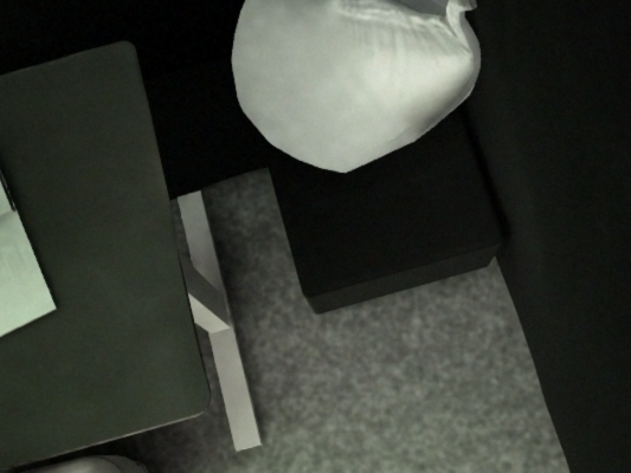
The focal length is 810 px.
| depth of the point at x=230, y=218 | 204 cm |
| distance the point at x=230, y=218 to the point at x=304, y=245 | 38 cm |
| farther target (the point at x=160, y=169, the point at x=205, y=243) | The point at x=205, y=243 |
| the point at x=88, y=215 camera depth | 121 cm |
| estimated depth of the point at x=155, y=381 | 114 cm |
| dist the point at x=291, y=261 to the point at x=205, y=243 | 22 cm |
